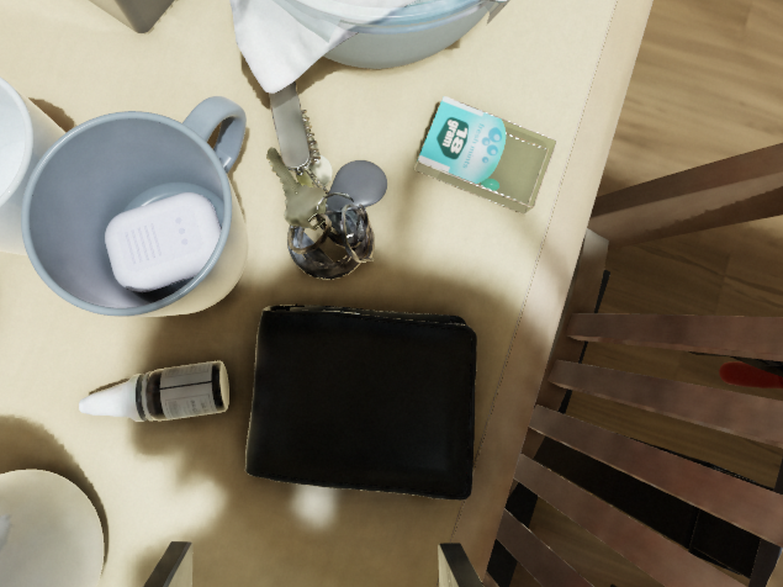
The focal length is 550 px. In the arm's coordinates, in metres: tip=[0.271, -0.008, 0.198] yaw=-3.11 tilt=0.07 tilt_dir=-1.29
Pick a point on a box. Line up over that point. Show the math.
Box: pixel (472, 144)
Going straight down, the gripper lands at: (322, 481)
Offset right in the picture ≈ 0.085 m
Offset up in the picture ≈ 0.181 m
Picture right, in the arm's axes = (cos(yaw), sin(yaw)) = (cos(-3.11), sin(-3.11)) = (-1.000, -0.032)
Picture up, in the arm's axes = (-sin(yaw), cos(yaw)) = (0.032, -1.000)
Move = offset right × picture right + offset up × picture up = 0.085 × (-1.000, -0.032) + 0.181 × (0.032, -1.000) = (-0.079, -0.184) m
Goal = tip + move = (0.271, -0.008) + (-0.079, -0.184) = (0.192, -0.192) m
Distance to move = √((-0.079)² + (-0.184)²) = 0.200 m
Lined up before the move (within 0.02 m)? 0.200 ≥ 0.02, so no
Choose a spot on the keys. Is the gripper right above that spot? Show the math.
Keys: pixel (308, 201)
Going straight down, the gripper lands at: (322, 481)
Offset right in the picture ≈ -0.007 m
Offset up in the picture ≈ 0.150 m
Picture right, in the arm's axes = (cos(yaw), sin(yaw)) = (cos(-3.11), sin(-3.11)) = (-1.000, -0.032)
Picture up, in the arm's axes = (-sin(yaw), cos(yaw)) = (0.032, -1.000)
Move = offset right × picture right + offset up × picture up = -0.007 × (-1.000, -0.032) + 0.150 × (0.032, -1.000) = (0.012, -0.150) m
Goal = tip + move = (0.271, -0.008) + (0.012, -0.150) = (0.283, -0.158) m
Distance to move = √(0.012² + (-0.150)²) = 0.150 m
Lined up (within 0.02 m)? 0.150 ≥ 0.02, so no
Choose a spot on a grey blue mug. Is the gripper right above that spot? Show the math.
Grey blue mug: pixel (160, 157)
Going straight down, the gripper lands at: (322, 481)
Offset right in the picture ≈ -0.080 m
Offset up in the picture ≈ 0.165 m
Picture right, in the arm's axes = (cos(yaw), sin(yaw)) = (cos(-3.11), sin(-3.11)) = (-1.000, -0.032)
Picture up, in the arm's axes = (-sin(yaw), cos(yaw)) = (0.032, -1.000)
Move = offset right × picture right + offset up × picture up = -0.080 × (-1.000, -0.032) + 0.165 × (0.032, -1.000) = (0.085, -0.162) m
Goal = tip + move = (0.271, -0.008) + (0.085, -0.162) = (0.356, -0.170) m
Distance to move = √(0.085² + (-0.162)²) = 0.183 m
Lined up (within 0.02 m)? 0.183 ≥ 0.02, so no
